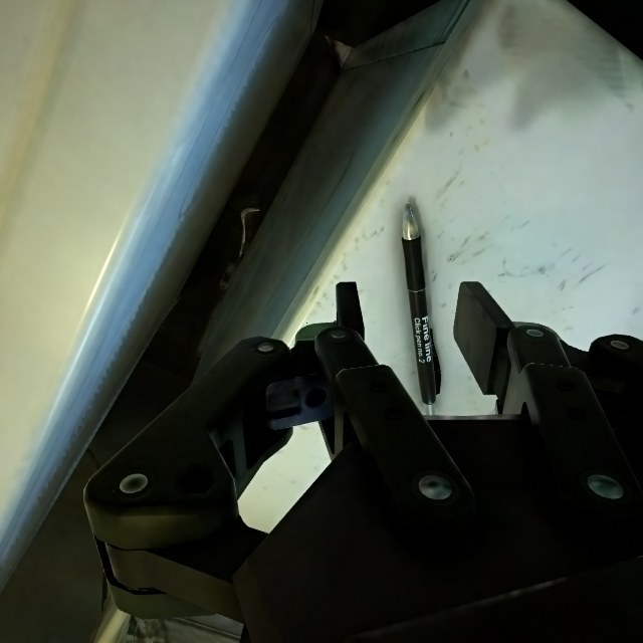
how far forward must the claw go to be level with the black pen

~11.7 cm.

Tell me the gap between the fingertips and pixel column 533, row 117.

~16.4 cm.

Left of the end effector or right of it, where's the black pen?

Right.

